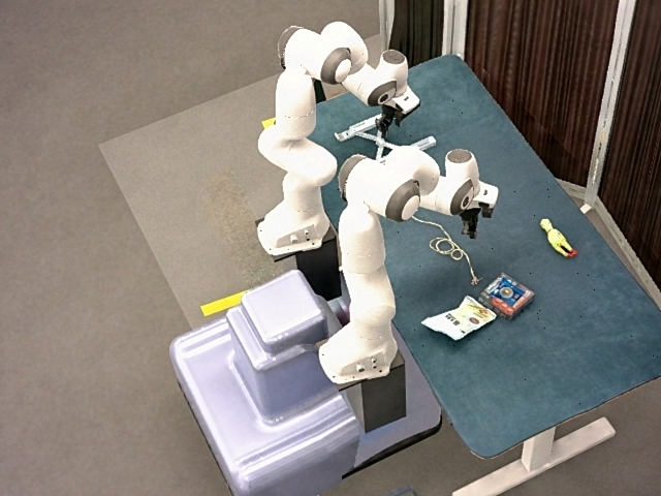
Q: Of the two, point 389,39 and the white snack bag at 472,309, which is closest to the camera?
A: white snack bag at 472,309
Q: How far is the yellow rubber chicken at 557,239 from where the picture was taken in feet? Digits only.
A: 11.5
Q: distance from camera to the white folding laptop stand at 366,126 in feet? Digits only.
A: 12.7
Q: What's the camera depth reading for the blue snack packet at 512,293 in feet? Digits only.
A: 11.1
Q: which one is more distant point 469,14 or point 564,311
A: point 469,14
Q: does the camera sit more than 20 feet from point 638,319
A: no
